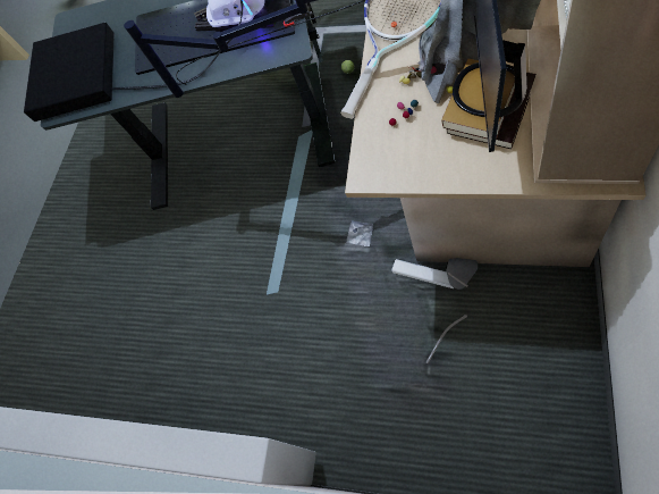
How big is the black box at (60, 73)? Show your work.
True span: about 31.3 cm
Edge pixels: (27, 83), (113, 60)
Apparent span = sqrt((113 - 27)^2 + (83 - 60)^2) = 89 px
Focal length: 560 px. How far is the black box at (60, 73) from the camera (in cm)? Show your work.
Distance = focal length * true span / apparent span = 560 * 31.3 / 89 = 196.9 cm
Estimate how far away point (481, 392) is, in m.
2.033
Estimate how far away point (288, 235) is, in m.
2.490
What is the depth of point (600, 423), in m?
1.916
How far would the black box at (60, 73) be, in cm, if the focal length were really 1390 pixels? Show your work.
Distance = focal length * true span / apparent span = 1390 * 31.3 / 89 = 488.8 cm
